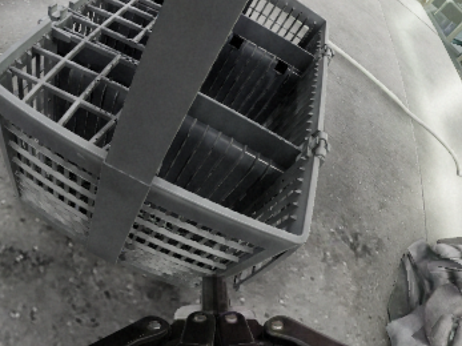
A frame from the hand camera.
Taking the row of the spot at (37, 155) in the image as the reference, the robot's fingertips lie below it.
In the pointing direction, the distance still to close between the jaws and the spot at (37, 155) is 5.4 cm.
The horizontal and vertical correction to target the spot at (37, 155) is 11.9 cm to the left and 6.5 cm up.
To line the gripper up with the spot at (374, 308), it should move 15.4 cm to the right and 8.3 cm down.
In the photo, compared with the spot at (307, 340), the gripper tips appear higher.
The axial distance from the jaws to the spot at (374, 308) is 8.5 cm.
